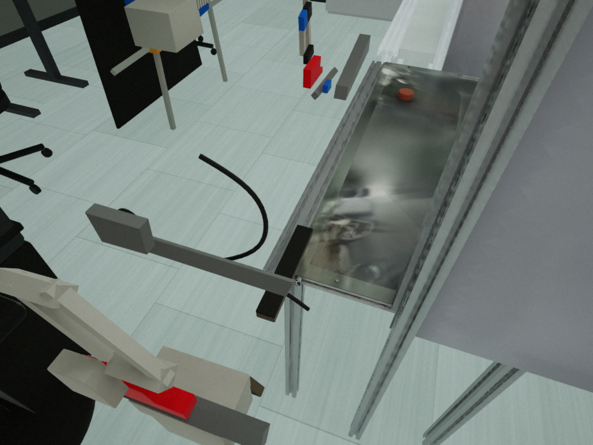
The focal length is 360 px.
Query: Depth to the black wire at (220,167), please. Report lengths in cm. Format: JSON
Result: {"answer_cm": 39.2}
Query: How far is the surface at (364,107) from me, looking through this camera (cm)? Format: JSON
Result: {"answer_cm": 131.7}
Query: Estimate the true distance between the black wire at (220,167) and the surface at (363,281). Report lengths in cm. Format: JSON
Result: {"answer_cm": 49.2}
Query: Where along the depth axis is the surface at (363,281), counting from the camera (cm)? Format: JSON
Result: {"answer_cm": 78.6}
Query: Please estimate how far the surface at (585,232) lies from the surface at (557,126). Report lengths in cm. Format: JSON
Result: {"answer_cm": 16.6}
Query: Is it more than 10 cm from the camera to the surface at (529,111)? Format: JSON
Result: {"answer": true}
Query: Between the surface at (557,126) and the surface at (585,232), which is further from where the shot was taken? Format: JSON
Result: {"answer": "surface at (585,232)"}
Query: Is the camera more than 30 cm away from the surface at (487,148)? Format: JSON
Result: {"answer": true}
